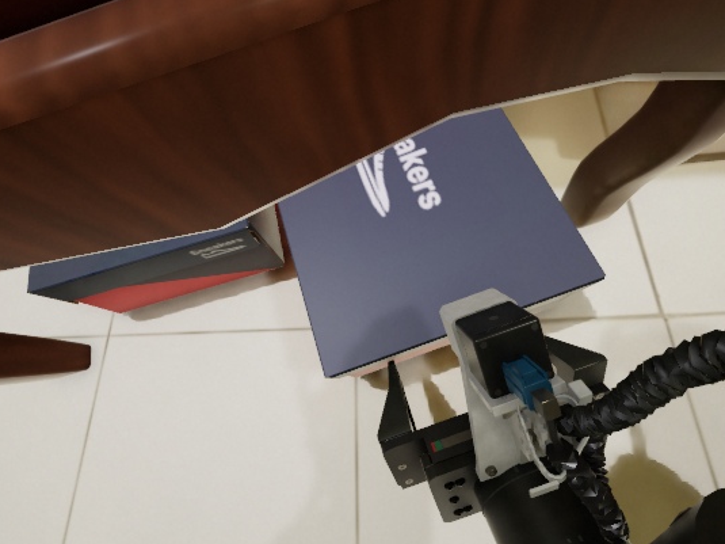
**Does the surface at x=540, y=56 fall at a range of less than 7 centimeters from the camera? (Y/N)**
N

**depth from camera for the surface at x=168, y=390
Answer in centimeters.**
39.2 centimeters

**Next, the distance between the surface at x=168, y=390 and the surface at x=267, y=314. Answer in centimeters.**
13.5 centimeters

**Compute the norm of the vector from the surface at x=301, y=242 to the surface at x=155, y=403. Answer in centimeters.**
26.3 centimeters

